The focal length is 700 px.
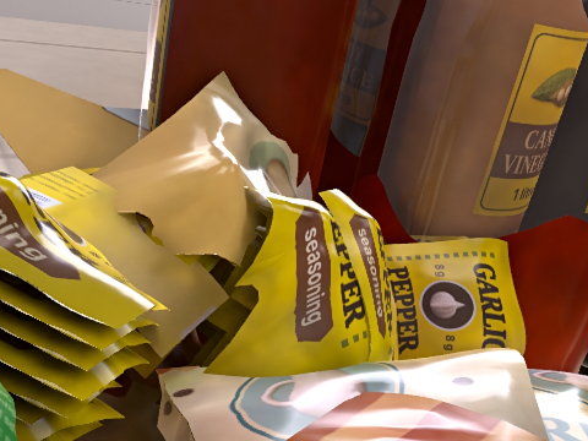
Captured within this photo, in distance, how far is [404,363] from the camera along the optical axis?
0.21m

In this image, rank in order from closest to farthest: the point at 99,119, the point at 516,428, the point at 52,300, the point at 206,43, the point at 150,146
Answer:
the point at 52,300
the point at 516,428
the point at 150,146
the point at 206,43
the point at 99,119

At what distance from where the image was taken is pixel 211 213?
0.22 m

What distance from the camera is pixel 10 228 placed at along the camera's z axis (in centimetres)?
14.2

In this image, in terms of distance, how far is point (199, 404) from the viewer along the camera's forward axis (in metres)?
0.20

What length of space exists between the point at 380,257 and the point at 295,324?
0.04 meters

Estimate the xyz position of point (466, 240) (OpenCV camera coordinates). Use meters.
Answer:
(0.080, 0.009, 0.321)

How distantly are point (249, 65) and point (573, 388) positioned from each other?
16.5 centimetres

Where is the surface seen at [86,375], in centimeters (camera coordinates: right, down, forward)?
(-4.3, 3.2, 14.6)

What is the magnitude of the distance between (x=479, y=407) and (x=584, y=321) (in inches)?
9.25

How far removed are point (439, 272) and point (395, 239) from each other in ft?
0.10

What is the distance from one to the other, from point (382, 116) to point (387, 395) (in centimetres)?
17.0

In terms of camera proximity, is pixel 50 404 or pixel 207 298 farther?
pixel 207 298

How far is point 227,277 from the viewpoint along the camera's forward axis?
0.24 meters

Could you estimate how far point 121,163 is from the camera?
0.24m

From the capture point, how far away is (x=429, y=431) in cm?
16.2

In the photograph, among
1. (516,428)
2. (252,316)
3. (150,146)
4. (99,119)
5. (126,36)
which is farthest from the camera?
(126,36)

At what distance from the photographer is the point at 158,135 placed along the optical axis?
248mm

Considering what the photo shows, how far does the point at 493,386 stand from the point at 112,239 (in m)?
0.12

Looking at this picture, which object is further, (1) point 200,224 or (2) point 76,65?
(2) point 76,65

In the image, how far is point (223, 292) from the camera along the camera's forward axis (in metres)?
0.23

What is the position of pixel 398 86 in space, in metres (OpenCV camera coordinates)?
(0.048, -0.061, 0.317)

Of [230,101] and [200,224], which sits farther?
[230,101]
